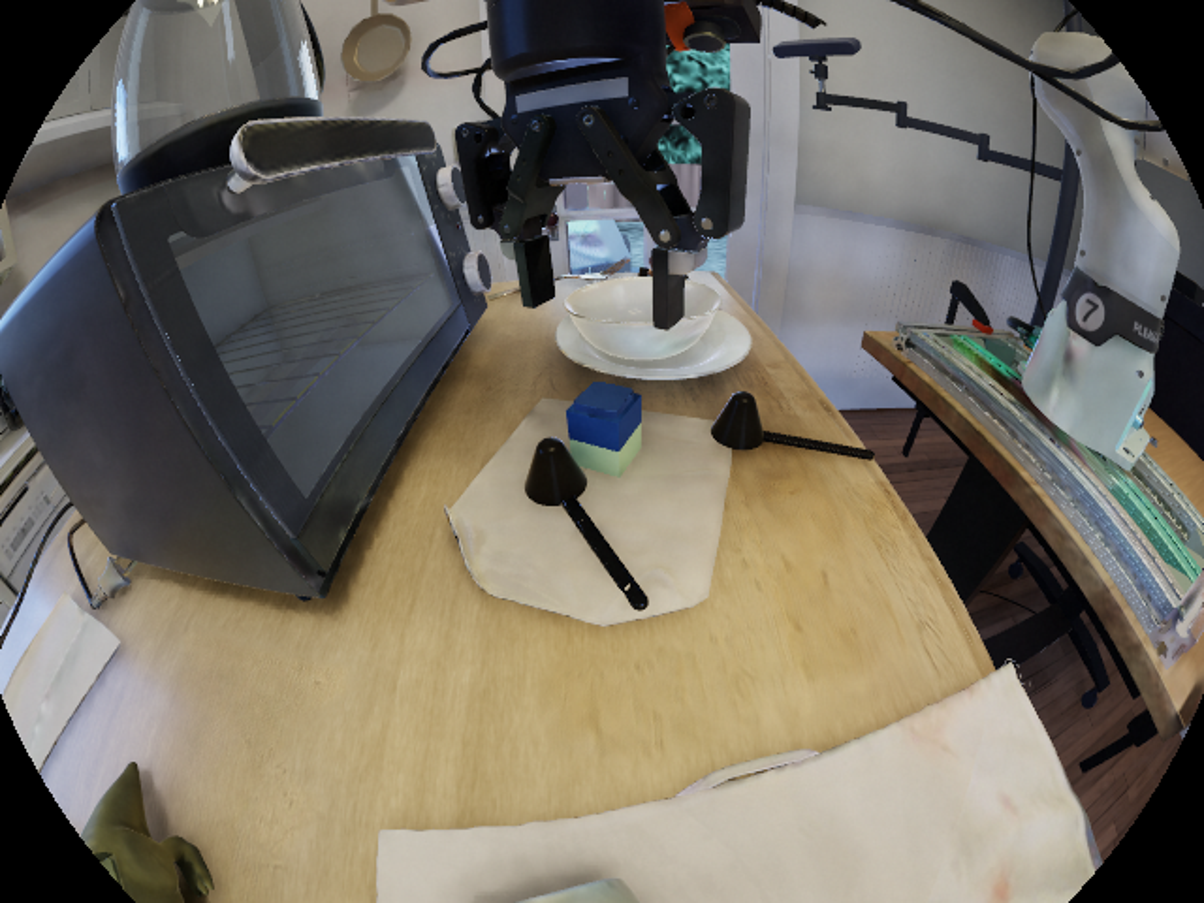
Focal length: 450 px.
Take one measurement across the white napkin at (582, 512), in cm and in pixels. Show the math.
Physical size ≈ 14.6 cm
Edges: (461, 495), (720, 532)
Apparent size = √((720 - 461)² + (532 - 495)²) = 262 px
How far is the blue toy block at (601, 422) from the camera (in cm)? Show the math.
Physical size ≈ 3.7 cm
Edges: (595, 445), (612, 383)
Apparent size = √((612 - 595)² + (445 - 383)²) = 64 px
Depth = focal length × physical size / apparent size = 450 × 3.7 / 64 = 26.0 cm
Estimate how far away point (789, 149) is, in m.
1.230
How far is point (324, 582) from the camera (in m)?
0.174
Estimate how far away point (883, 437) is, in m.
1.747
